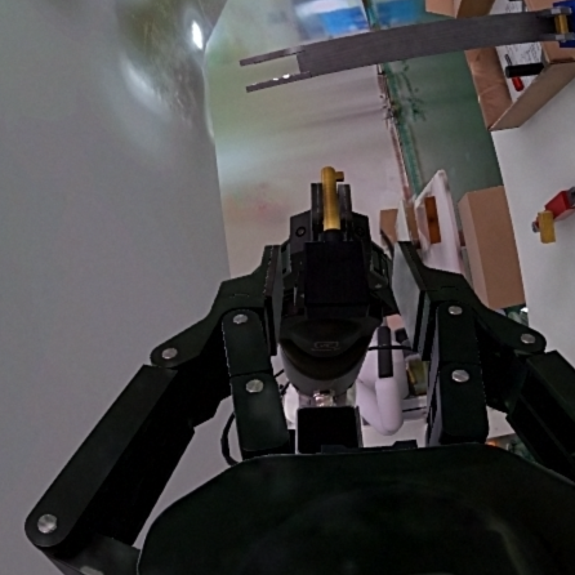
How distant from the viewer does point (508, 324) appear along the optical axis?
10.7 centimetres

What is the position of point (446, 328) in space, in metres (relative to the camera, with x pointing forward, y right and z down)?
(0.109, 0.041, 0.011)

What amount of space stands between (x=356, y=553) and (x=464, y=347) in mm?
64

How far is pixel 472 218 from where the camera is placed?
53.44 inches

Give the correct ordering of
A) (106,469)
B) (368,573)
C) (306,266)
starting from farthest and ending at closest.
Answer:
1. (306,266)
2. (106,469)
3. (368,573)

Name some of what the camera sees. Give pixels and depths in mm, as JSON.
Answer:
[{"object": "grey forked bar", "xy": [364, 47], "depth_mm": 227}, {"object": "ram", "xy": [545, 222], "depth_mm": 445}]

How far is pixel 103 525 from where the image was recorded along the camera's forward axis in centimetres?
7.2

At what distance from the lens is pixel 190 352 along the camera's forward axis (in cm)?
10.6

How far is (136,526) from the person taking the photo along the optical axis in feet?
0.27

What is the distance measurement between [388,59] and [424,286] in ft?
0.55

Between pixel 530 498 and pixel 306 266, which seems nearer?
pixel 530 498

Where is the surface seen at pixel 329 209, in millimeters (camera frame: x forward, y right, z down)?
(186, 18, -33)

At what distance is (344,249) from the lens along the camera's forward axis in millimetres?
171

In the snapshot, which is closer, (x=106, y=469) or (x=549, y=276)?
(x=106, y=469)

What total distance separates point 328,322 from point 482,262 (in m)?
1.24

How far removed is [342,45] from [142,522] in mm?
247

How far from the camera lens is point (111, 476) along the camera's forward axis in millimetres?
74

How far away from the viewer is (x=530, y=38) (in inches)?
8.24
